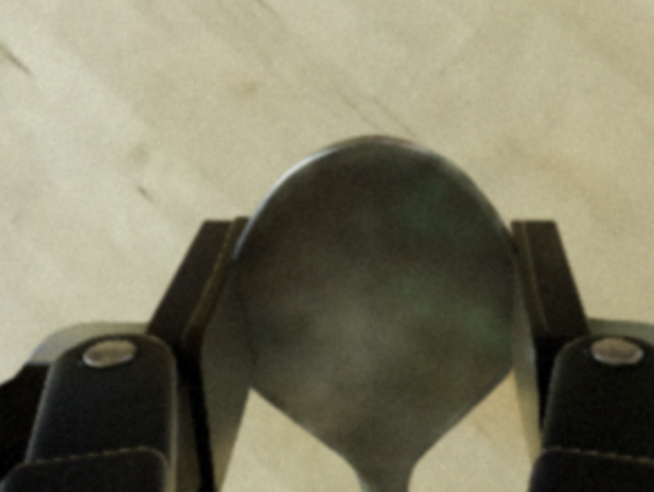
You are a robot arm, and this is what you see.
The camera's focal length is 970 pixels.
Is the gap between the camera and the spoon at x=361, y=332 smaller than 7.3 cm? (Y/N)
Answer: N.
Is the gap between the camera and the surface at x=416, y=283 smaller than 10 cm? (Y/N)
Answer: N.
Is the gap between the camera and the surface at x=307, y=312 smaller than 30 cm? (Y/N)
Answer: Y.
Is the gap between the camera and the surface at x=357, y=188 smaller than 5 cm? (Y/N)
Answer: N.
